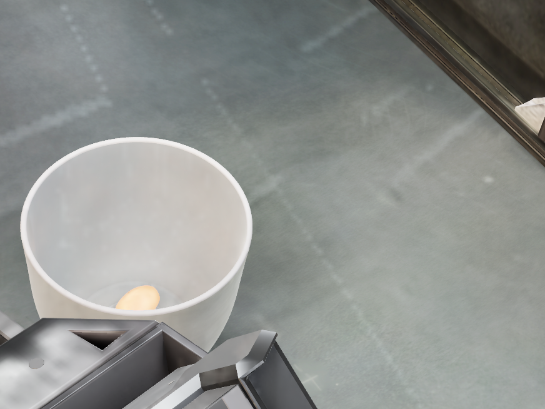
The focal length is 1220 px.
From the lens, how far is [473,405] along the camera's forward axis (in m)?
0.74

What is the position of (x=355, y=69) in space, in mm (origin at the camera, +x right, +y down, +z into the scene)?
(63, -102, 924)

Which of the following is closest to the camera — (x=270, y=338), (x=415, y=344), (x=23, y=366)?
(x=270, y=338)

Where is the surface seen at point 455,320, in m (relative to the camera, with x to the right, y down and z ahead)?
(0.117, 0.074, 0.779)

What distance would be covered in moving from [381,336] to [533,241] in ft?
0.46

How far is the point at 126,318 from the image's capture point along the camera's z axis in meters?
0.62

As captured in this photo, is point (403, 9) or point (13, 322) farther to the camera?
point (403, 9)

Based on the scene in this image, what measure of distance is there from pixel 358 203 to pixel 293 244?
0.06m

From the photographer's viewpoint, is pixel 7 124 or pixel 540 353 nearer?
pixel 540 353

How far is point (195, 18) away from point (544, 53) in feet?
0.87

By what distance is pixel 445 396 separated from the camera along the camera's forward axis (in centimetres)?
74.0

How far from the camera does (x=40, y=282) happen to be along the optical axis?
2.091ft

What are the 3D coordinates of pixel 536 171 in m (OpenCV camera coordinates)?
(0.189, -0.024, 0.874)

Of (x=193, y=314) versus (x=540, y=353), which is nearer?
(x=193, y=314)

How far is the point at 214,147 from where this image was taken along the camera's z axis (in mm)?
855

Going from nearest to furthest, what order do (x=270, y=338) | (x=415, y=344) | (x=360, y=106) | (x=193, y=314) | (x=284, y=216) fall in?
(x=270, y=338) < (x=193, y=314) < (x=415, y=344) < (x=284, y=216) < (x=360, y=106)

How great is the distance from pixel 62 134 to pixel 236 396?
0.55m

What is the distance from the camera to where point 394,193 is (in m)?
0.84

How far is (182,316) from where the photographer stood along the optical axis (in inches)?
24.91

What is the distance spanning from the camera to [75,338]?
15.97 inches

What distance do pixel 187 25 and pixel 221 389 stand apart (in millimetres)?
636

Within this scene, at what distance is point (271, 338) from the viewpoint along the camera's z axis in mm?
350

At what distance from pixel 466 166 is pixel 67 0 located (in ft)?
1.08
